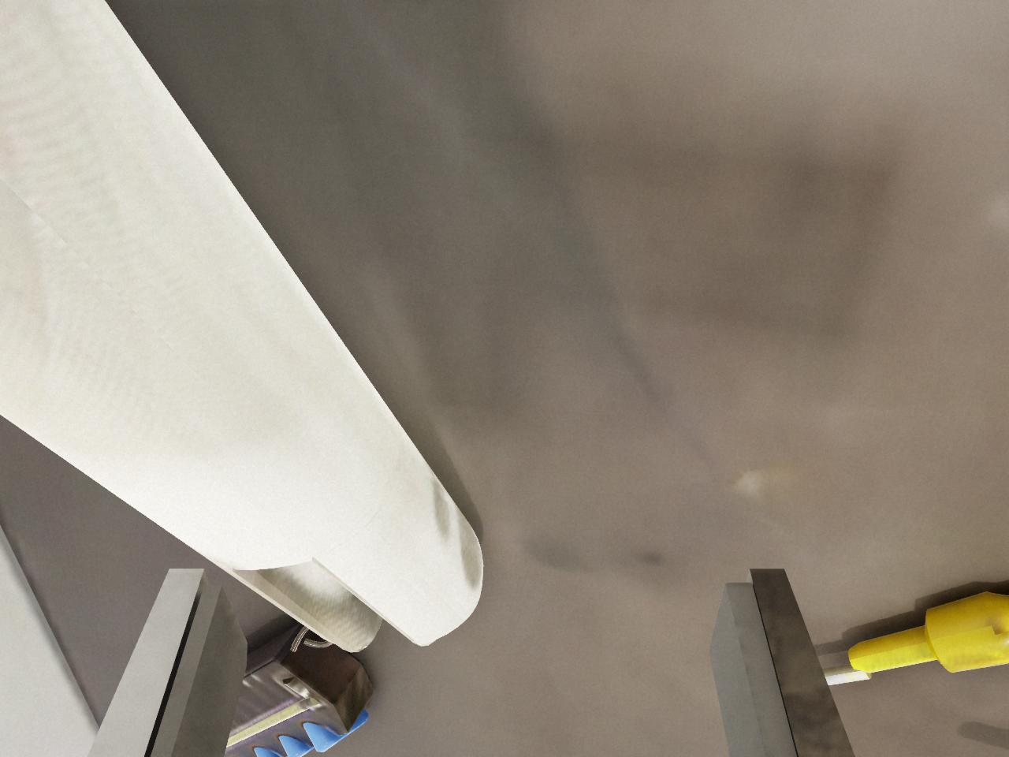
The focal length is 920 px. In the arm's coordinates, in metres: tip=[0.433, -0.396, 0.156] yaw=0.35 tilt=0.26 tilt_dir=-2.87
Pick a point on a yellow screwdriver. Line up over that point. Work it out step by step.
Yellow screwdriver: pixel (971, 637)
Going straight down, the gripper lands at: (608, 235)
Gap right in the picture ≈ 0.091 m
Gap up in the picture ≈ -0.084 m
Picture right, in the arm's axes = (cos(yaw), sin(yaw)) = (cos(0.35), sin(0.35)) = (0.939, 0.343)
Picture up, in the arm's axes = (-sin(yaw), cos(yaw)) = (-0.343, 0.939)
Move = gap right × picture right + gap up × picture up = 0.091 × (0.939, 0.343) + (-0.084) × (-0.343, 0.939) = (0.114, -0.048) m
Target = tip + move = (0.433, -0.396) + (0.114, -0.048) = (0.547, -0.444) m
Distance to move = √(0.114² + (-0.048)²) = 0.124 m
Lined up already (within 0.02 m)? 0.124 ≥ 0.02, so no
